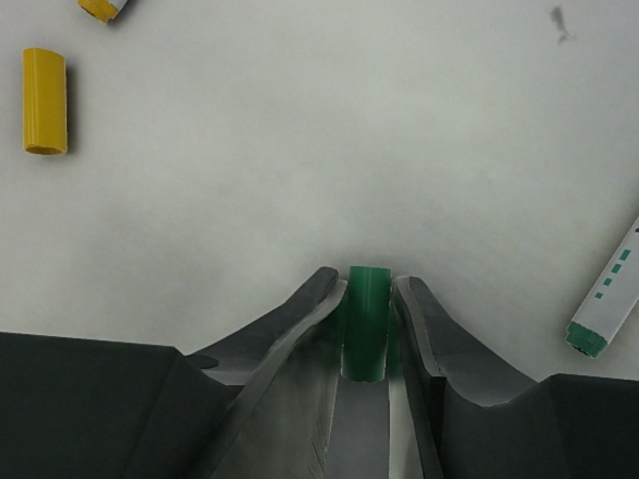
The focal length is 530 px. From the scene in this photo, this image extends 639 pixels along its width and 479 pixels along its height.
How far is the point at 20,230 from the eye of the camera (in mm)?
177

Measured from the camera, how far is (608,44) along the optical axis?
0.533 feet

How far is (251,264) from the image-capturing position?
0.169m

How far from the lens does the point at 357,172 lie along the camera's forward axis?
0.167 metres

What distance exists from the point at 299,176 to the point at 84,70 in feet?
0.262

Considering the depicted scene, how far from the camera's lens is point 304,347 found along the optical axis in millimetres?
84

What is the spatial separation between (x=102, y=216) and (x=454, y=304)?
0.115 meters

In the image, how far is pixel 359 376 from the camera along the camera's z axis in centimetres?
14.1

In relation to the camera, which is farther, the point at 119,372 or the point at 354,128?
the point at 354,128

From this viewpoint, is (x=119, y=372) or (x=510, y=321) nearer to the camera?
(x=119, y=372)

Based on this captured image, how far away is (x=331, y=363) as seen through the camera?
115 mm

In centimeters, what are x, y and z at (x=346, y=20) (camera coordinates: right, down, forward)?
(0.9, -7.1, 17.1)

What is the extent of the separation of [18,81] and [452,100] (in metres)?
0.142

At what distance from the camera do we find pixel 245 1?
0.575 ft

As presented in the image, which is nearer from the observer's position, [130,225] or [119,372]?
[119,372]

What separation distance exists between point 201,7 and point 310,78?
4.4cm

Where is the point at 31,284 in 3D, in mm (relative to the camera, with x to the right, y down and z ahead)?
(-92, 14, 176)
